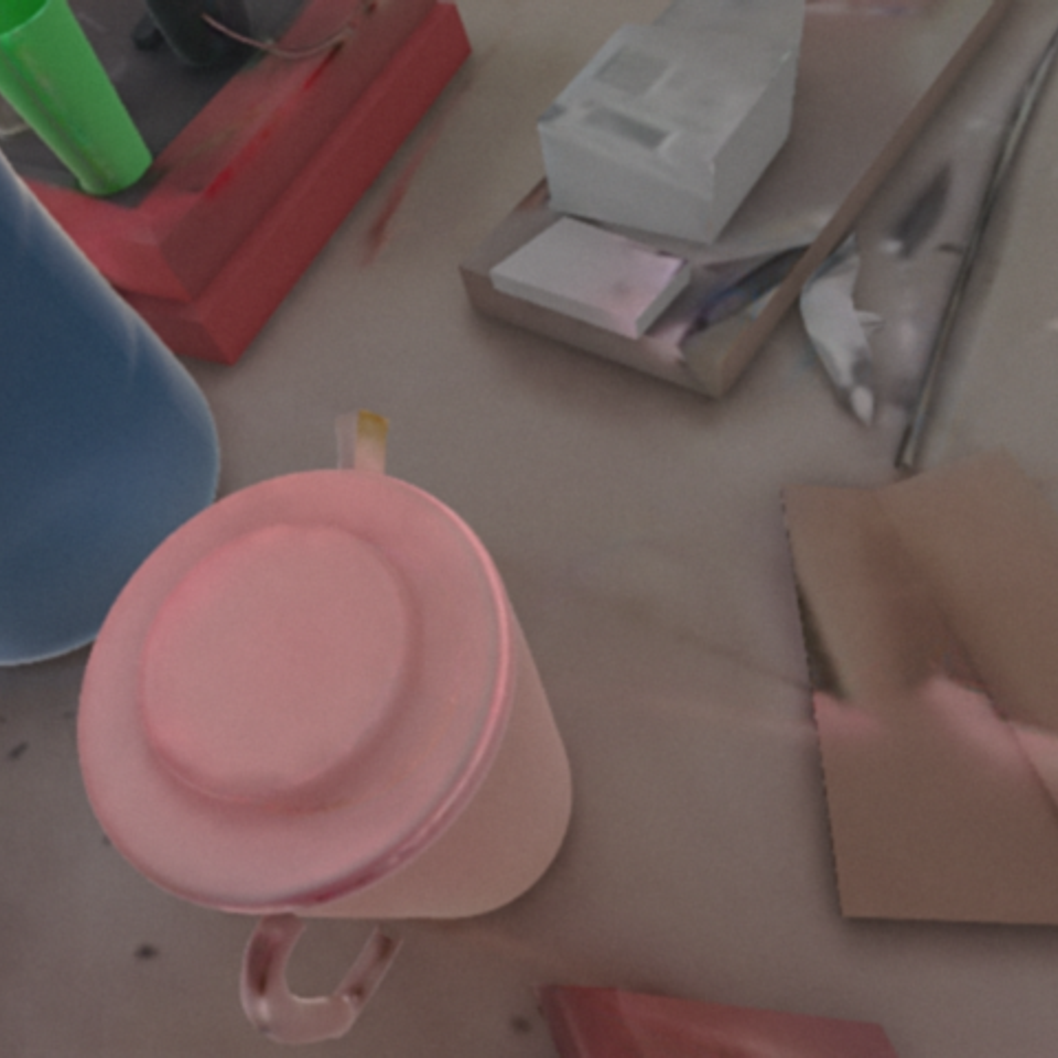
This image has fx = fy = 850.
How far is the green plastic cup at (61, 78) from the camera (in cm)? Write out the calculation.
True size ≈ 6.4 cm
Opposite edges: (22, 114), (92, 50)
Apparent size = √((92 − 22)² + (114 − 50)²) = 95 px
Depth = focal length × true size / apparent size = 850 × 6.4 / 95 = 57.3 cm
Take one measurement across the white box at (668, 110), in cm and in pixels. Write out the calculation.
True size ≈ 17.4 cm
Opposite edges: (557, 97), (790, 126)
Apparent size = √((790 − 557)² + (126 − 97)²) = 235 px
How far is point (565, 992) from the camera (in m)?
0.386
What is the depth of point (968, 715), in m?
0.445
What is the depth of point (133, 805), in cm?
26.2
